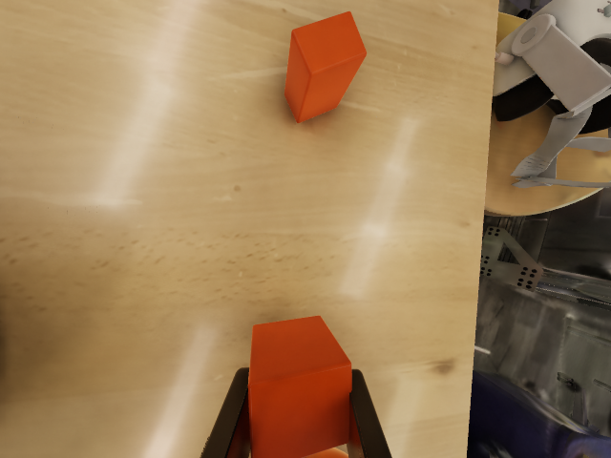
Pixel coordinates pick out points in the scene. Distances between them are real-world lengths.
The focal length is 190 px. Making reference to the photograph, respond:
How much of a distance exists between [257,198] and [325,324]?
0.242 ft

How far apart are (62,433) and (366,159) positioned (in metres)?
0.22

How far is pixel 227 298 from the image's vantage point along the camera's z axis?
10.5 centimetres

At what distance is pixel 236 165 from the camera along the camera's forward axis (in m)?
0.10

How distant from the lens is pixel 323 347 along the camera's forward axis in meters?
0.07

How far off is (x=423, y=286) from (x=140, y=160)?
0.18 m

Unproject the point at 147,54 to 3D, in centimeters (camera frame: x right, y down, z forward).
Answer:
(-8.0, -8.8, 9.5)

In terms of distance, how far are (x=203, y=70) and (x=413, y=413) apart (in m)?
0.25

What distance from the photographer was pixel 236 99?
4.06 inches

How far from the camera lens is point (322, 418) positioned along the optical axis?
2.30 inches

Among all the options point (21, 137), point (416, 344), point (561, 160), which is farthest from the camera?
point (561, 160)

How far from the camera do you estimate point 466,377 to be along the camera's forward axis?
0.456ft

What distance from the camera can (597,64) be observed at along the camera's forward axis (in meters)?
0.17

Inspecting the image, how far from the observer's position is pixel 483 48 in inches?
5.25

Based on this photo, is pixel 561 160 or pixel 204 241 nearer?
pixel 204 241

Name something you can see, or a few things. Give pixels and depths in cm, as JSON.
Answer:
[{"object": "orange block", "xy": [314, 388], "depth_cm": 5.7}]

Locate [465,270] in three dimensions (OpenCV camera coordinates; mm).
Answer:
(116, 30, 136)

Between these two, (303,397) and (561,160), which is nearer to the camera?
(303,397)
